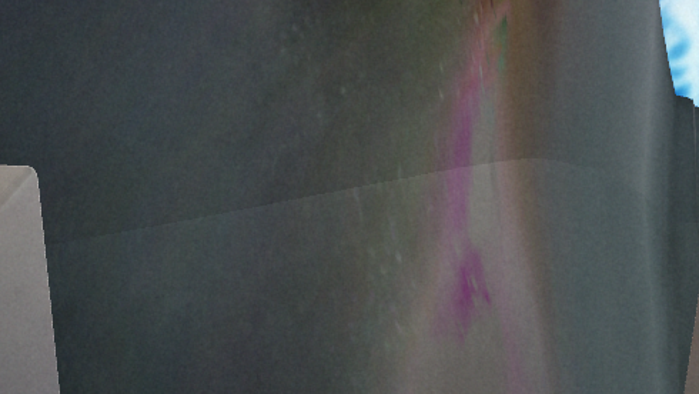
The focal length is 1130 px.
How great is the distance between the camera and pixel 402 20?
0.170 m

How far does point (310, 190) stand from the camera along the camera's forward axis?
0.158 meters

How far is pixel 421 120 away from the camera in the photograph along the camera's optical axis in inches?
6.12

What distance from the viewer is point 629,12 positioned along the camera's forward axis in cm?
17.1

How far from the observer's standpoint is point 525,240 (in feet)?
0.460

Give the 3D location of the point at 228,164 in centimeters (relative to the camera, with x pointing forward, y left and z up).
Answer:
(16.8, 1.8, 0.5)

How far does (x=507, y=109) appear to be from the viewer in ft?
0.493

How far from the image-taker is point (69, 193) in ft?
0.593

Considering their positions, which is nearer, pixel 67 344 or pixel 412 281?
pixel 412 281

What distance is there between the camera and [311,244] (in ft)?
0.506

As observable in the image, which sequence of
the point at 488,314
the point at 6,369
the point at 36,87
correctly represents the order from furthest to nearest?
the point at 36,87 → the point at 488,314 → the point at 6,369

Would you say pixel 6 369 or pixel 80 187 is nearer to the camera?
pixel 6 369

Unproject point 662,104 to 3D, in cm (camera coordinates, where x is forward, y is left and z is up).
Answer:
(16.9, -4.7, 1.4)

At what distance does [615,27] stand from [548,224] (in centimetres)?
4.0

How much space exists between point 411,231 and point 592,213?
0.023 metres

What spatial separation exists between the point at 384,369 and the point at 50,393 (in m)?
0.073

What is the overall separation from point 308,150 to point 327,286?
2.2 centimetres

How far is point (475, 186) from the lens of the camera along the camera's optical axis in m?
0.146

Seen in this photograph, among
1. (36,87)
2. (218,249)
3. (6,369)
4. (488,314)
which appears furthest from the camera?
(36,87)

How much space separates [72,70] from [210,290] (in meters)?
0.059

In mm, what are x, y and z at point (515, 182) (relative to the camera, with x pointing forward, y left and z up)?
(144, -21, 2)

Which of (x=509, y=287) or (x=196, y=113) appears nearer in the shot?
(x=509, y=287)

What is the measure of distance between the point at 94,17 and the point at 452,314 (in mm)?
98
